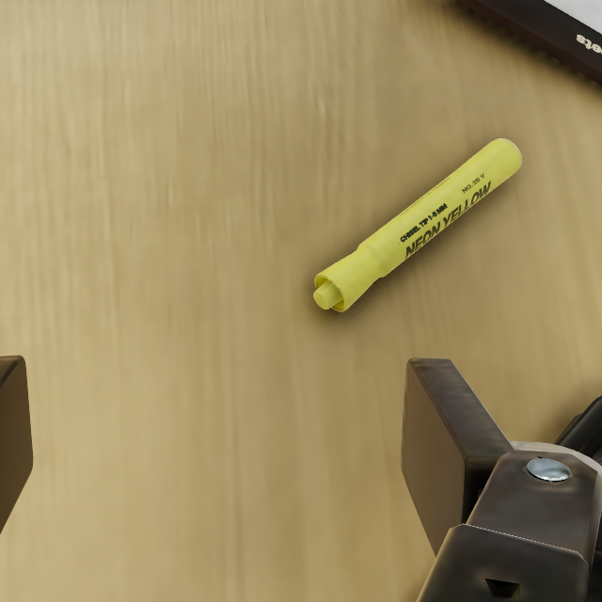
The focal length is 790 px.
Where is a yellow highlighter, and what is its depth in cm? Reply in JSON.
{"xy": [474, 175], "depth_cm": 34.7}
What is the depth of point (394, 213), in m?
0.353
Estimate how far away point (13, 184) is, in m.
0.319
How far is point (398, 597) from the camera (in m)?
0.302
